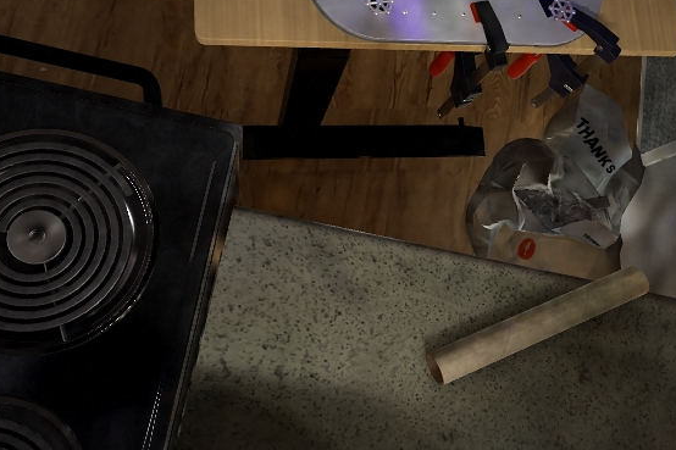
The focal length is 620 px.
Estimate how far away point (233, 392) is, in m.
0.654
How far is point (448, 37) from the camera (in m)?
0.815
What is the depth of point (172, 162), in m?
0.640
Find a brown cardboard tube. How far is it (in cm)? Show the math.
Pixel: (454, 354)
Opposite edges: (429, 371), (646, 276)
Span in pixels = √((646 - 429)² + (371 - 276)²) = 237 px
Physical span ≈ 27.8 cm
Depth = focal length · physical span / span in pixels = 620 · 27.8 / 237 = 72.7 cm
